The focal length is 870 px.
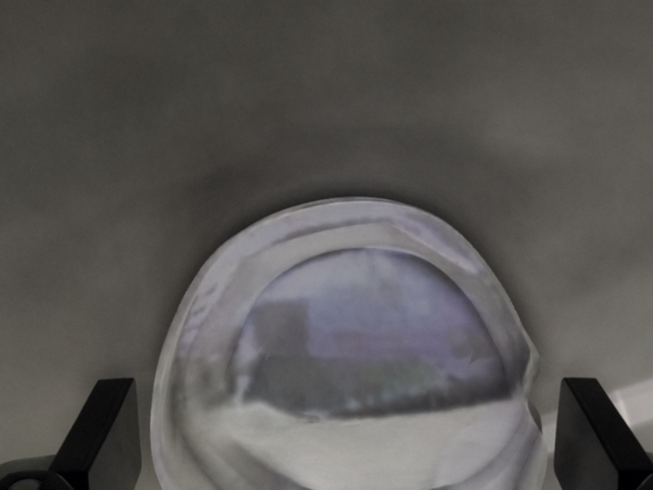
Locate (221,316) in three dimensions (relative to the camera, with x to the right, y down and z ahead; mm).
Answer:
(-21, 15, 177)

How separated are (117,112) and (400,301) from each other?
69 mm

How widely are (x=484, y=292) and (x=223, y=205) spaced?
0.06m

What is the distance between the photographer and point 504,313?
0.17 m

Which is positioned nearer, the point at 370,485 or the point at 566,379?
the point at 566,379

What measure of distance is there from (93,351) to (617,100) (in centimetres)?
12.2

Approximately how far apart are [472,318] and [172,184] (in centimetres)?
6.8

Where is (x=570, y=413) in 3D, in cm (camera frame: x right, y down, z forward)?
(4.7, 3.2, 16.6)

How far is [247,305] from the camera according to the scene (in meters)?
0.18

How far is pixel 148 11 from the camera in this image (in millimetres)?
169

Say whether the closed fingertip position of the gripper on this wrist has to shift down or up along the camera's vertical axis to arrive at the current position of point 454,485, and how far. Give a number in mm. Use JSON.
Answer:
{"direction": "down", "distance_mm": 21}

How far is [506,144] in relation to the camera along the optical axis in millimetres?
177

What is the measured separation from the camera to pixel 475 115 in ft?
0.57

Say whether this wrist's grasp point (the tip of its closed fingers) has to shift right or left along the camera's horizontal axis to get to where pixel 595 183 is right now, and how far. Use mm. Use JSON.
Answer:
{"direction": "right", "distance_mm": 51}

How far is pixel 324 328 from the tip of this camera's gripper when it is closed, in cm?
2.0

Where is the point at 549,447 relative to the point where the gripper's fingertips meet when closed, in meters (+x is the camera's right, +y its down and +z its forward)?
(0.046, 0.013, 0.008)

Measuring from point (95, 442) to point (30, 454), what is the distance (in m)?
0.06

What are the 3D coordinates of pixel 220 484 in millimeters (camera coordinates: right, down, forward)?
(-22, 51, 184)

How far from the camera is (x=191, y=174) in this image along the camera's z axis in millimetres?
178

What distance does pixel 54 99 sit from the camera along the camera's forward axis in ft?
0.57

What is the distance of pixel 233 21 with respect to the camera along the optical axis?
6.68 inches

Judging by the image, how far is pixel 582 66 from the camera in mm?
172

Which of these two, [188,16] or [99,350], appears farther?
[99,350]
